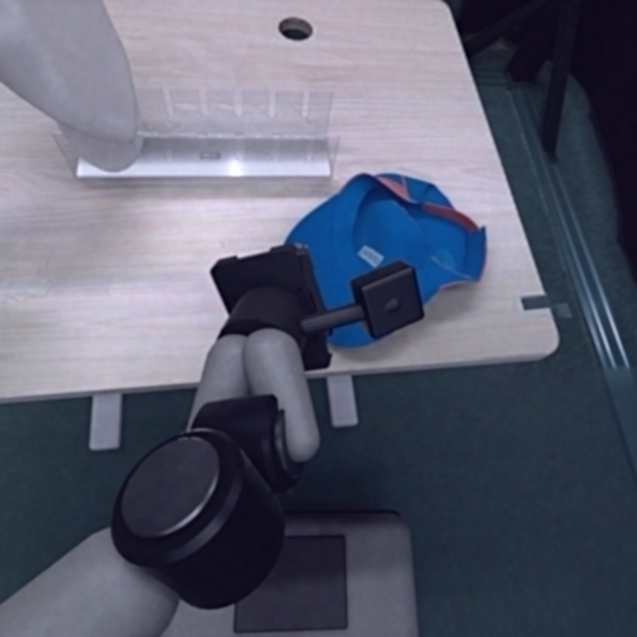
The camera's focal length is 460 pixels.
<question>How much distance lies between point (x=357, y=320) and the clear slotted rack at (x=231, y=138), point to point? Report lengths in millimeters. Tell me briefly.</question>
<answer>287 mm</answer>
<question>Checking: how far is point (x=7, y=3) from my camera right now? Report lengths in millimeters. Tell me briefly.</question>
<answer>Looks like 306 mm.</answer>
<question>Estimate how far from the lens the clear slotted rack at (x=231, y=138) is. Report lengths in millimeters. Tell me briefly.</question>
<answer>It's 489 mm away.</answer>
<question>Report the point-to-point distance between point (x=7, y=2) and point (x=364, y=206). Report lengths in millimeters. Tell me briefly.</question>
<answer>roughly 362 mm</answer>
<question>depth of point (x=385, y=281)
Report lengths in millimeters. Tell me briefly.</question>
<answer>Roughly 301 mm from the viewpoint.</answer>
